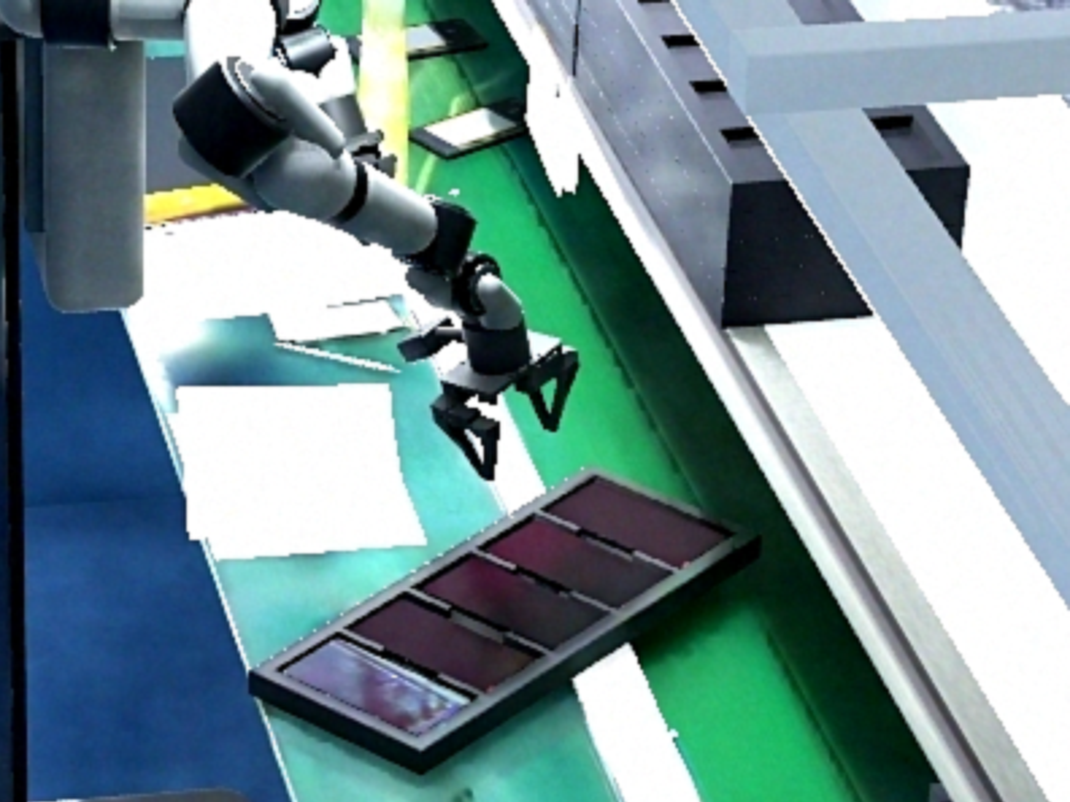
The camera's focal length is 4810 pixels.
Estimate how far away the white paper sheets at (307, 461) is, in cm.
467.5
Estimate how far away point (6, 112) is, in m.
4.419
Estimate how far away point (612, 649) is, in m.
4.360
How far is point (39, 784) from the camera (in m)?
5.516
